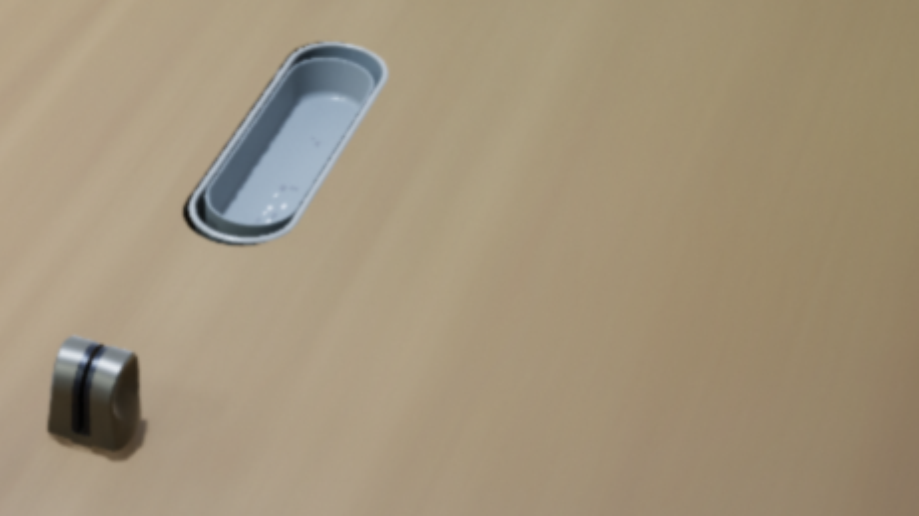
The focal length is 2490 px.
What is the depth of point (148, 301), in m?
1.350
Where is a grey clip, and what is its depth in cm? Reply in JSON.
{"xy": [108, 391], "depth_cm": 122.6}
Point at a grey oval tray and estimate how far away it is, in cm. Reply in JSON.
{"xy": [250, 184], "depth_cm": 149.0}
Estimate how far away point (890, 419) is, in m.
1.299
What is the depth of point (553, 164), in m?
1.474
